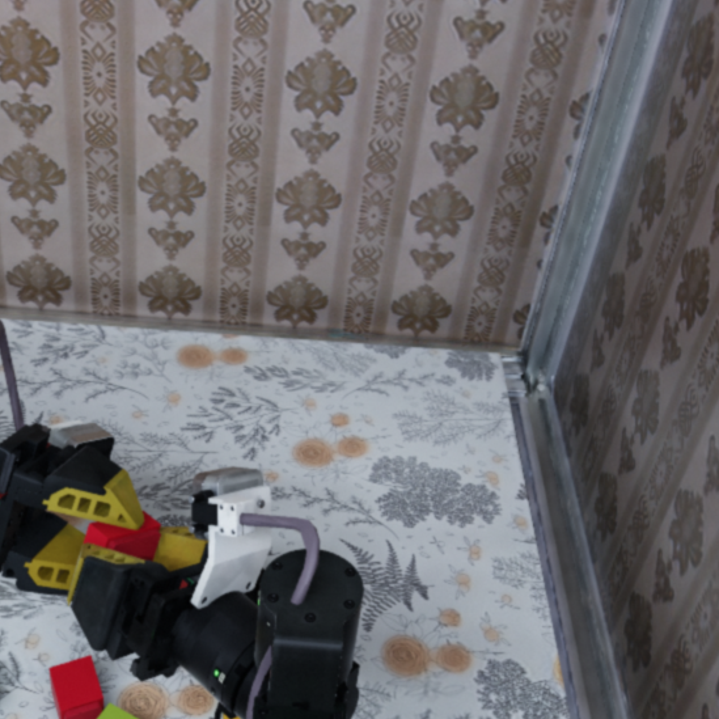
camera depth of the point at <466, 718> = 88.9 cm
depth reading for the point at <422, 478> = 107.5 cm
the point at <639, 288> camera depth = 99.6 cm
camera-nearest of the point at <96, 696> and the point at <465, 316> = the point at <96, 696>
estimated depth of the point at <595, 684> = 98.1 cm
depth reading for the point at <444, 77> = 104.3 cm
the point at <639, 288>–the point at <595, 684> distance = 35.8 cm
